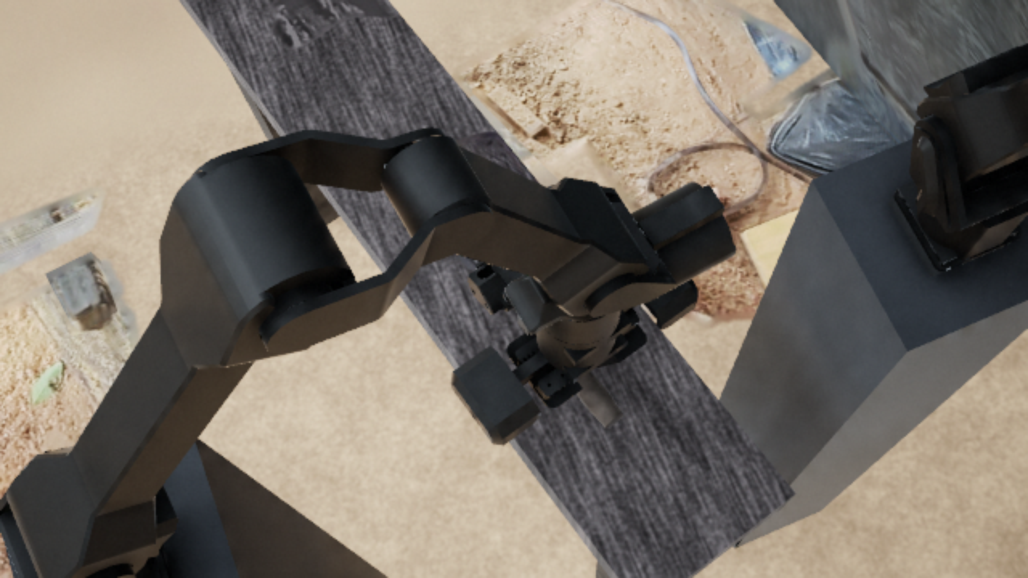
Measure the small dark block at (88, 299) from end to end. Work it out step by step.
True span ~ 10.7 cm
Edges: (69, 261), (99, 320)
Span in pixels = sqrt((99 - 69)**2 + (320 - 261)**2) = 66 px
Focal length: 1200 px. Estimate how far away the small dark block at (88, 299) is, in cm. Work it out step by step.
Depth = focal length * true span / span in pixels = 1200 * 10.7 / 66 = 194.5 cm
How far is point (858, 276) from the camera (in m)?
0.845
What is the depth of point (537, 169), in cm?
194.2
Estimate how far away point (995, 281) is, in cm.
82.6
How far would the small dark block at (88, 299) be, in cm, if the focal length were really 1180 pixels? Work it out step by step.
Depth = focal length * true span / span in pixels = 1180 * 10.7 / 66 = 191.3 cm
